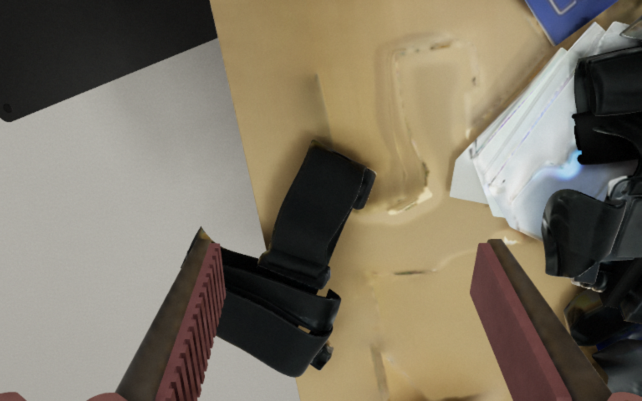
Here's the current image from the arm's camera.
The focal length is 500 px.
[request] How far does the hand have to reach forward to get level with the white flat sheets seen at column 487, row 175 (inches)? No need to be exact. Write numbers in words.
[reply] five inches
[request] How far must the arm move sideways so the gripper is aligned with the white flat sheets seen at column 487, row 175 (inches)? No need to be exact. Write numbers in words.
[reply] four inches right
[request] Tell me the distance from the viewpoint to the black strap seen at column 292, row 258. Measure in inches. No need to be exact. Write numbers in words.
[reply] twelve inches
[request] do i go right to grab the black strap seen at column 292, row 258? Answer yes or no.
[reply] no
